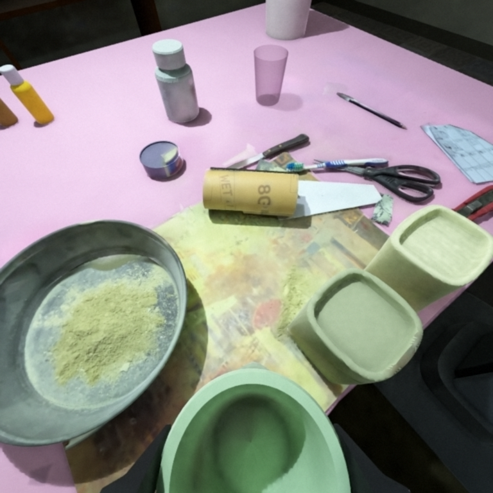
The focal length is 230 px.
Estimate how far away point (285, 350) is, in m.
0.269
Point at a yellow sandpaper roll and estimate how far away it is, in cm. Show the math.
Location: (266, 196)
Edge pixels: (203, 187), (297, 193)
Apparent size = sqrt((297 - 203)^2 + (193 - 187)^2) = 94 px
Physical size ≈ 13.0 cm
Depth = focal length * physical size / apparent size = 230 * 13.0 / 94 = 31.8 cm
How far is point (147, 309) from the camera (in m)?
0.287
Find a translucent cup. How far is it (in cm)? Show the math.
Location: (270, 91)
Edge pixels: (255, 75), (284, 75)
Apparent size = 284 - 255 = 29 px
Physical size ≈ 5.8 cm
Depth = focal length * physical size / apparent size = 230 * 5.8 / 29 = 46.0 cm
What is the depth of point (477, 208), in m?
0.354
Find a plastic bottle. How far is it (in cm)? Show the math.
Location: (180, 98)
Edge pixels: (161, 96), (195, 90)
Apparent size = sqrt((195 - 161)^2 + (96 - 90)^2) = 35 px
Physical size ≈ 6.6 cm
Depth = focal length * physical size / apparent size = 230 * 6.6 / 35 = 43.4 cm
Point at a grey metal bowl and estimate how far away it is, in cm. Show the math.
Location: (81, 365)
Edge pixels: (94, 220), (94, 429)
Apparent size = 429 - 220 = 209 px
Physical size ≈ 22.5 cm
Depth = focal length * physical size / apparent size = 230 * 22.5 / 209 = 24.8 cm
